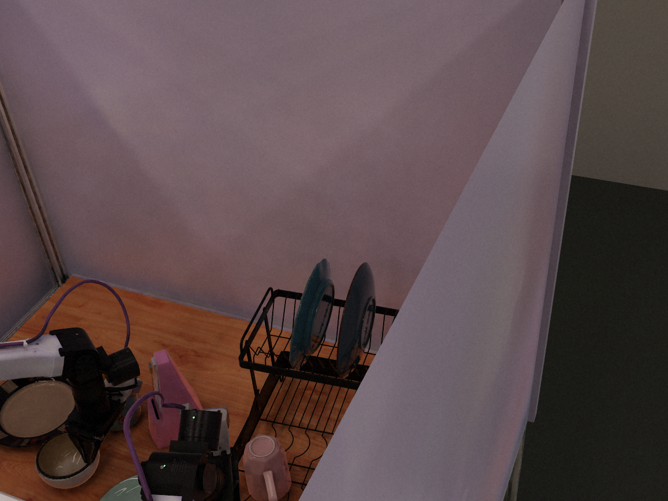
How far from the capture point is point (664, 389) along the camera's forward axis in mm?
2666

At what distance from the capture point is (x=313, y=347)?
1.48 metres

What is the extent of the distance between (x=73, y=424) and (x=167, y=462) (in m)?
0.54

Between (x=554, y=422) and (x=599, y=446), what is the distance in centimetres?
15.6

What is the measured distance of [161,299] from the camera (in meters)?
2.02

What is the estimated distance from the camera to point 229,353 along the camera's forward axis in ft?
6.04

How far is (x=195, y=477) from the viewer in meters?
1.01

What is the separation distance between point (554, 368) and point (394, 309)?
1.39 m

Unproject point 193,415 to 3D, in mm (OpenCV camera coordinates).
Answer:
(-191, 224, 1111)

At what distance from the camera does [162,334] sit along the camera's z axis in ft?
6.24

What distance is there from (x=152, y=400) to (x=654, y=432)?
1.64 meters

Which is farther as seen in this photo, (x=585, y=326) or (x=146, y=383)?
(x=585, y=326)

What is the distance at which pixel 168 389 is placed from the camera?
158.0 centimetres

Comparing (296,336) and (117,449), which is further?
(117,449)

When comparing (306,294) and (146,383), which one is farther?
(146,383)

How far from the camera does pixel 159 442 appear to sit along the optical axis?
5.345ft

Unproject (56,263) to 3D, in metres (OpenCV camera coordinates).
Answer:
(-0.705, 0.032, 2.079)
